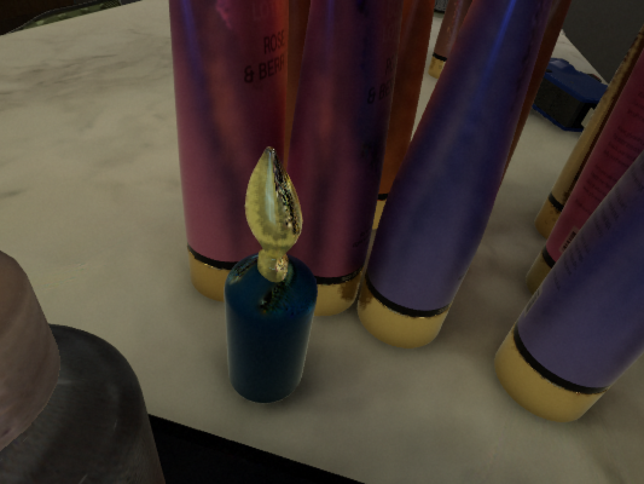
Any idea how far the purple lotion tube at (561, 330) is from the dark blue perfume bottle at (254, 352)?
[a] 44.7 centimeters
[b] 23.6 centimeters
[c] 12.4 centimeters
c
Any idea how far the surface at (474, 124) is from the surface at (272, 69)?
[a] 4.0 centimeters
[b] 8.1 centimeters
b
Any idea how far the surface at (300, 115) is from the surface at (293, 251)?
[a] 7.0 centimeters
[b] 3.4 centimeters
[c] 14.3 centimeters
a
Any idea how far the surface at (516, 113) is from the surface at (230, 261)?
[a] 14.2 centimeters
[b] 8.5 centimeters
a
Tell me the distance from the camera to the purple lotion tube at (561, 330).
[a] 17.1 centimeters
[b] 9.4 centimeters
a
